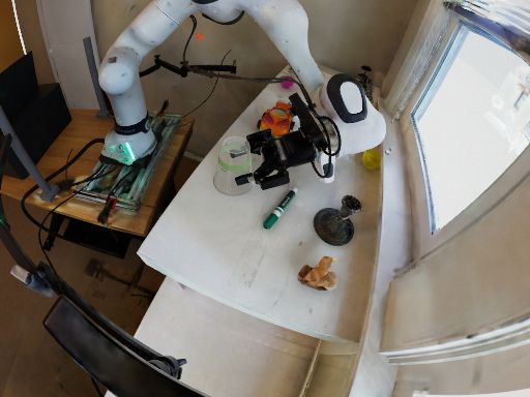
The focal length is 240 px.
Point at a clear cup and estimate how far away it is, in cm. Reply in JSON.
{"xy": [234, 158], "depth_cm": 43.4}
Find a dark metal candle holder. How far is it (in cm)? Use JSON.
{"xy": [327, 232], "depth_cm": 47.4}
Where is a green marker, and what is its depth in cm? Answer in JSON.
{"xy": [293, 191], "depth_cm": 51.4}
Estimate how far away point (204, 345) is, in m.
0.489
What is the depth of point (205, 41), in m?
1.151
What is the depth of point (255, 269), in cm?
41.7
